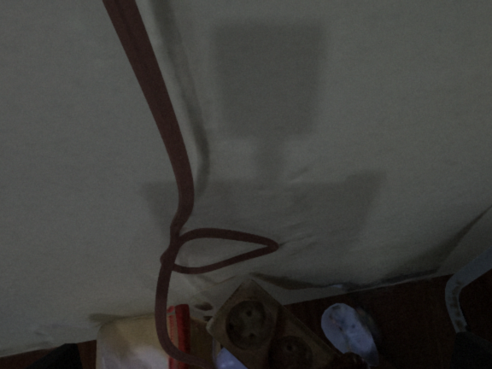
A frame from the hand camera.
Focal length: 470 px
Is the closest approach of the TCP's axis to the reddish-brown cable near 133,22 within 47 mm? no
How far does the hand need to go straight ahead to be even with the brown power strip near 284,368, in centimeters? The remaining forward travel before the fingers are even with the brown power strip near 284,368 is 24.1 cm.
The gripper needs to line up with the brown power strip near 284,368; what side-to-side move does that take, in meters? The left-right offset of the brown power strip near 284,368 with respect to the end effector is 0.025 m right.
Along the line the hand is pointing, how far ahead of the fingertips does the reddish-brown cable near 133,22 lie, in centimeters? The along-axis distance from the fingertips to the reddish-brown cable near 133,22 works out to 3.5 cm.
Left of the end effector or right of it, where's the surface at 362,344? To reach the surface at 362,344, the hand has to go right.
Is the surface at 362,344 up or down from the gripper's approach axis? In the gripper's own frame, the vertical direction toward the surface at 362,344 is down.
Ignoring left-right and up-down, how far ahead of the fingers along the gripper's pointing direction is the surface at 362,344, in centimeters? The approach depth from the fingertips to the surface at 362,344 is about 29.8 cm.
